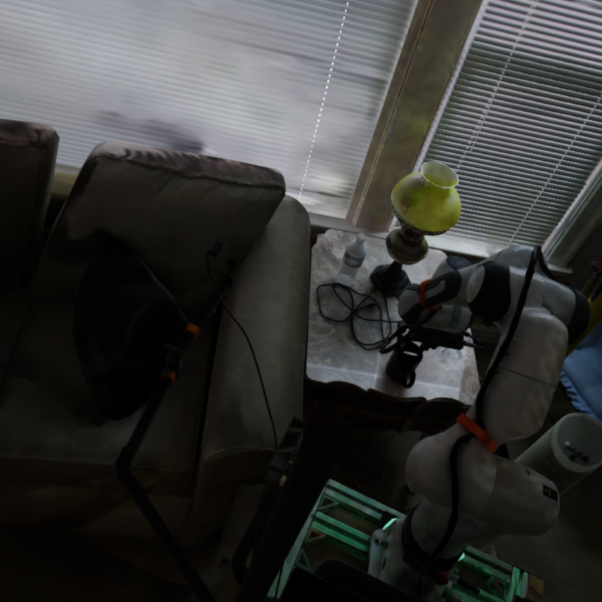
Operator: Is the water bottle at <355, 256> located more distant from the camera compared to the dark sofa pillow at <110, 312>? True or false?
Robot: true
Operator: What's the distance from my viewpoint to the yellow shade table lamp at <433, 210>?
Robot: 1.73m
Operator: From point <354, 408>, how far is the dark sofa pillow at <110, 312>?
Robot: 0.75m
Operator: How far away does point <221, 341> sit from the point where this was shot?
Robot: 1.67m
